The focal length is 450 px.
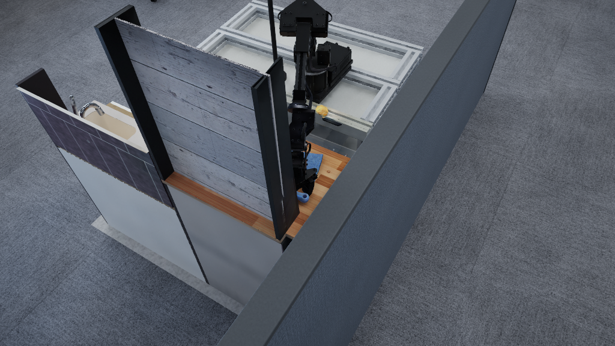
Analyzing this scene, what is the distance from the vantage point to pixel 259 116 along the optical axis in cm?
70.2

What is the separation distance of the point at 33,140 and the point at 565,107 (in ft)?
7.928

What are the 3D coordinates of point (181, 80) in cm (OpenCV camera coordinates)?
(-22.9, -16.9, 81.4)

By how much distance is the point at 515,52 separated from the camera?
2329mm

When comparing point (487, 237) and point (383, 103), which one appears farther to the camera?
point (487, 237)

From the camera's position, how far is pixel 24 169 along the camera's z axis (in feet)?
6.210

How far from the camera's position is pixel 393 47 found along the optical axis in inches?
56.97

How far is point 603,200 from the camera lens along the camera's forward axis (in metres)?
1.708

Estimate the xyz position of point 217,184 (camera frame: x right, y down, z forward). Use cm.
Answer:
(-20.8, 2.7, 103.4)

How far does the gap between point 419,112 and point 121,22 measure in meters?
0.596

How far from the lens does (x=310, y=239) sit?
700 millimetres

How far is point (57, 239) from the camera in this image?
1660mm

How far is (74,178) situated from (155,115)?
1103 mm

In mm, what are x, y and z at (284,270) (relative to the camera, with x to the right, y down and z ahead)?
(-34, 145, 668)

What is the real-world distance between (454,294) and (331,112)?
0.746 meters

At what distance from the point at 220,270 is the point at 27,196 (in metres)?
0.989

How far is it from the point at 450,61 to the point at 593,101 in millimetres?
1468

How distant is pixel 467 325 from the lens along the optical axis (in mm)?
1413

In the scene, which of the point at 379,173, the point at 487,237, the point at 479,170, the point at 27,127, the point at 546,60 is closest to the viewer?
the point at 379,173

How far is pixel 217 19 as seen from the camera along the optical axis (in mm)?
2611

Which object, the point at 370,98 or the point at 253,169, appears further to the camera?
the point at 370,98

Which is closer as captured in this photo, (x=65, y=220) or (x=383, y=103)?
(x=383, y=103)

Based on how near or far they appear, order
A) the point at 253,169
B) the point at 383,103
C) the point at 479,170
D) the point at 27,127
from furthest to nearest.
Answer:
1. the point at 27,127
2. the point at 479,170
3. the point at 383,103
4. the point at 253,169
